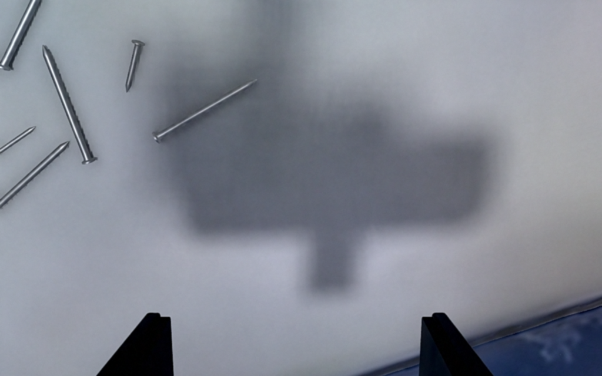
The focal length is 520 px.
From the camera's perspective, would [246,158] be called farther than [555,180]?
No

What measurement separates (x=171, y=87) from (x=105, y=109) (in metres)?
0.034

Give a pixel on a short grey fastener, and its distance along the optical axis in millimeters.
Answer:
(133, 57), 245 millimeters

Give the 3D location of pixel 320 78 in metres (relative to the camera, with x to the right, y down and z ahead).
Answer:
(0.010, -0.055, 0.261)

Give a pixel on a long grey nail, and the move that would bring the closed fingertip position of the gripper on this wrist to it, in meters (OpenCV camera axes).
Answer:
[55, 81], offset (-0.113, -0.098, 0.091)

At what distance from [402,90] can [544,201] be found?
0.108 m

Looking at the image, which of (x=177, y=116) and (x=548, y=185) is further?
(x=548, y=185)

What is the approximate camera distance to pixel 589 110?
282mm

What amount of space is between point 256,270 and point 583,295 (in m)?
0.202

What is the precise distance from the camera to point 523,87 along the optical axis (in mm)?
273

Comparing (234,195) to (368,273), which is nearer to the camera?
(234,195)

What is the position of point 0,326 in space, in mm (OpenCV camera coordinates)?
(-166, 76, 289)

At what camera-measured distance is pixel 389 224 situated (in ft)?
0.960

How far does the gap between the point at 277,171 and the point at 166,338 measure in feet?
0.463

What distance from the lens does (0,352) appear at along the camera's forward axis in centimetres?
29.5

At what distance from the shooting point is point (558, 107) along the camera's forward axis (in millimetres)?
279

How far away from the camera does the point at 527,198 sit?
11.66 inches

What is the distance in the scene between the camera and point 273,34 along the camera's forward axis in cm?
25.1

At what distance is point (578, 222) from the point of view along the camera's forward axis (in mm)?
305
